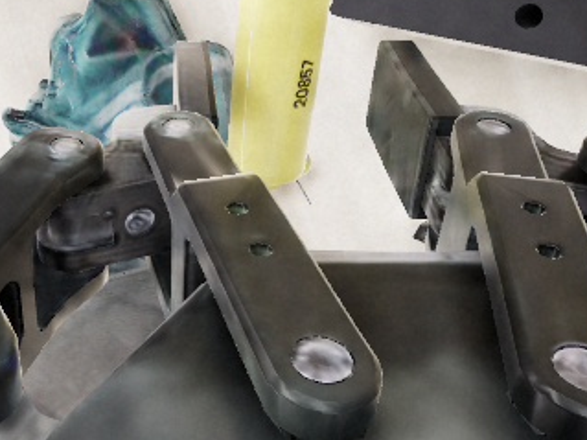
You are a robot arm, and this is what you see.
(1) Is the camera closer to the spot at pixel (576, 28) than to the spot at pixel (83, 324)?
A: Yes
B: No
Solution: A
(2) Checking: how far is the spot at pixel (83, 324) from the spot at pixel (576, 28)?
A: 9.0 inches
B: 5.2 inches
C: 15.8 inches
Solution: A
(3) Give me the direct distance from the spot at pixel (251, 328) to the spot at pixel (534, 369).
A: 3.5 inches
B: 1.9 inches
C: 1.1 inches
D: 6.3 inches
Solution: C
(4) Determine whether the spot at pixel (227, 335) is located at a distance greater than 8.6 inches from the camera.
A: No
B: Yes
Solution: A
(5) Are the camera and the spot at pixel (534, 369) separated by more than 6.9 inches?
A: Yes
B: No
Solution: B
